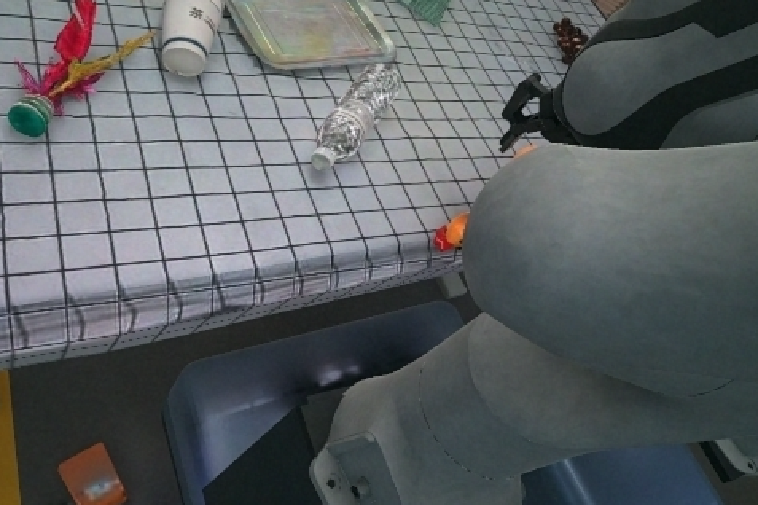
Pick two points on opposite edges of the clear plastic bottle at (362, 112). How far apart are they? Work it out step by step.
Actual span ≈ 5.9 cm
Opposite edges: (341, 97), (377, 124)
Span in the image = √((377 − 341)² + (124 − 97)²) = 45 px
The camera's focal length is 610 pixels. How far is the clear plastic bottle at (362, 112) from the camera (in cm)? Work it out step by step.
Distance = focal length × actual span ÷ span in the image = 610 × 5.9 ÷ 45 = 80.0 cm
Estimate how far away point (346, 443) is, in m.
0.517
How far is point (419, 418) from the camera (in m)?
0.457
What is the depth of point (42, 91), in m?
0.647
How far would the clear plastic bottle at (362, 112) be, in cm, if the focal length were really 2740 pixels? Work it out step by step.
Distance = focal length × actual span ÷ span in the image = 2740 × 5.9 ÷ 45 = 359.2 cm
